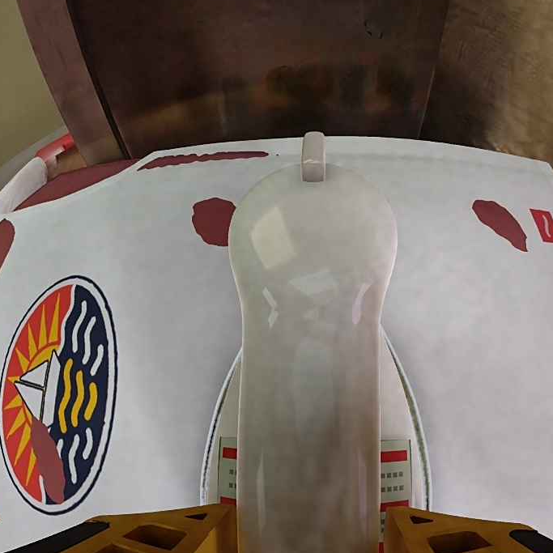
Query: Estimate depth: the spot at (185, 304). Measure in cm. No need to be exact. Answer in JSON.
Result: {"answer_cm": 20}
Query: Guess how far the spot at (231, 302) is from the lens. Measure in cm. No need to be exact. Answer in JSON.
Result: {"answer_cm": 20}
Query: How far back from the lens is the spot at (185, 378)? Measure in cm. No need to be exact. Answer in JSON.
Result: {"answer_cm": 18}
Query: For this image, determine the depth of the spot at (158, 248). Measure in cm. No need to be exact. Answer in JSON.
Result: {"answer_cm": 23}
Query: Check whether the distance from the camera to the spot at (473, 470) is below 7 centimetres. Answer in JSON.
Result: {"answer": false}
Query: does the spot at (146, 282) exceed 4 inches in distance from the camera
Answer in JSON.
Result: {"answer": true}
